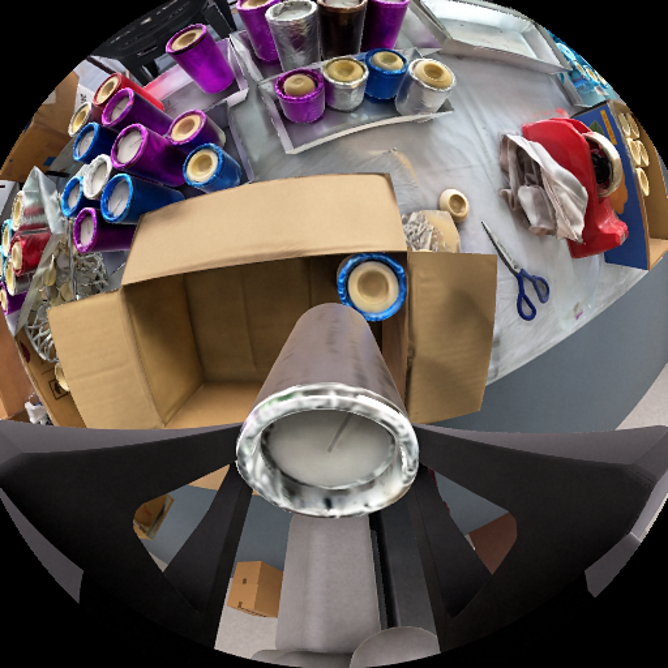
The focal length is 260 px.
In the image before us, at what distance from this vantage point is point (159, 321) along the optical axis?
0.23m

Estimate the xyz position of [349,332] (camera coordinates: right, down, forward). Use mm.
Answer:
(6, -1, 101)

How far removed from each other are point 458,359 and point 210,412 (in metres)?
0.26

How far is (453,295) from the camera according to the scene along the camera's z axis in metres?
0.18

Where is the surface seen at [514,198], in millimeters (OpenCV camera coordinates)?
(242, -181, 250)

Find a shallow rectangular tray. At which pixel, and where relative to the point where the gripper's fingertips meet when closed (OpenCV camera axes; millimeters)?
[356, 118], offset (30, -300, 152)

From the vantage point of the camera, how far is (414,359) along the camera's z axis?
19.4 centimetres

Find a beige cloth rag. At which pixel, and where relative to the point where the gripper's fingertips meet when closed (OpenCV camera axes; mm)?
[531,176], offset (262, -243, 138)

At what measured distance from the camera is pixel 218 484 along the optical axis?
231mm

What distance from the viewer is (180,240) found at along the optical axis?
177mm

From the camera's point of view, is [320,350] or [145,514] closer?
[320,350]

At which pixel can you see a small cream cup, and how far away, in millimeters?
(457, 200), 262 millimeters

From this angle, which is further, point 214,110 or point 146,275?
point 214,110

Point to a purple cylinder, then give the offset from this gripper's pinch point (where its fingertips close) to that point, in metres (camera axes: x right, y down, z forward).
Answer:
(217, 76), offset (-0.145, -0.360, 0.097)

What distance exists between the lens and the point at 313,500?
2.83 inches

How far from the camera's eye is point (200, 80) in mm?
174

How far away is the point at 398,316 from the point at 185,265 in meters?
0.18

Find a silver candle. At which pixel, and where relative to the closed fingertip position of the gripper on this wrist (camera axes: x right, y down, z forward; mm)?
(332, 435), offset (1, -8, -13)

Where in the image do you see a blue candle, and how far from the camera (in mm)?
(356, 281), 184 mm

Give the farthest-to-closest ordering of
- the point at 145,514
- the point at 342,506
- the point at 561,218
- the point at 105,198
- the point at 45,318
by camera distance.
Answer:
the point at 145,514, the point at 45,318, the point at 561,218, the point at 105,198, the point at 342,506

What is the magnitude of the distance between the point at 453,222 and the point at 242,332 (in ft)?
0.95

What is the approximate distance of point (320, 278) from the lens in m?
0.28

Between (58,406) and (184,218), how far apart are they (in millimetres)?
435
